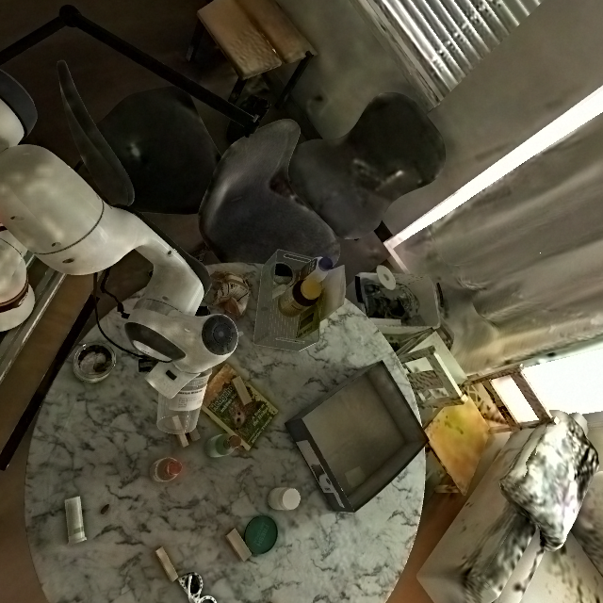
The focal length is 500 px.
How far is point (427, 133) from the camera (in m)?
2.09
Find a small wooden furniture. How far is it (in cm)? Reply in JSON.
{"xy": [246, 24], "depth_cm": 242.8}
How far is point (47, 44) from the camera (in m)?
2.21
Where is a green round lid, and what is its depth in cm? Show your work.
Location: (262, 535)
Opposite edges: (244, 534), (277, 534)
Size in the image = 277 - 244 = 33 px
Real size: about 8.5 cm
Depth = focal length * real size / size in the image = 500 * 8.5 / 33 = 128.8 cm
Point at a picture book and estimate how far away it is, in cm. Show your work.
Location: (246, 416)
Opposite edges: (209, 382), (263, 430)
Size in the image = sqrt((263 - 209)^2 + (430 - 382)^2) = 72 px
Real size: about 18.9 cm
Depth = focal length * real size / size in the image = 500 * 18.9 / 72 = 131.2 cm
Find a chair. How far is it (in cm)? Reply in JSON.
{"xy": [148, 160], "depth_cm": 177.1}
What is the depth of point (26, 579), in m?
1.55
